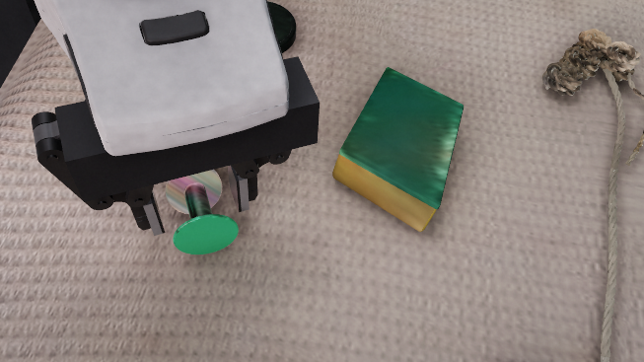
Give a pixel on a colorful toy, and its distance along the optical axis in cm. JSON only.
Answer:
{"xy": [218, 234], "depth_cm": 41.0}

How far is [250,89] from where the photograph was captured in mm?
219

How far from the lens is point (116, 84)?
0.213 meters

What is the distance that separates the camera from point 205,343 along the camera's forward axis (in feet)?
1.276

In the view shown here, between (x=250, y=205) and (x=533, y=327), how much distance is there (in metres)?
0.200

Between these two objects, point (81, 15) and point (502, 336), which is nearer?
point (81, 15)

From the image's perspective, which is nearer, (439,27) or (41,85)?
(41,85)

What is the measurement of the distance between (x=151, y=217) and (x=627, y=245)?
31.4 centimetres

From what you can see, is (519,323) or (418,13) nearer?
(519,323)

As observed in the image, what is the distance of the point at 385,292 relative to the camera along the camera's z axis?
41.1cm

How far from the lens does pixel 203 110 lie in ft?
0.707

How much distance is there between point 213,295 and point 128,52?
0.723ft

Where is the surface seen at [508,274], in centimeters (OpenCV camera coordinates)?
(12.3, 6.2, 42.1)

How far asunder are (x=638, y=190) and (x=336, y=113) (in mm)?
231

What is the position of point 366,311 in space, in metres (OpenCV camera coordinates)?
(0.028, 0.081, 0.404)

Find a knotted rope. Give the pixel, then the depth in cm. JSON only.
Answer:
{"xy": [577, 67], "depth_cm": 51.5}

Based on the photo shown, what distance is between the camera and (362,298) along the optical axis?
40.8 cm

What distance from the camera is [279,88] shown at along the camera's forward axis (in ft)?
0.730

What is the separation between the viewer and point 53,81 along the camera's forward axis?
0.500 metres
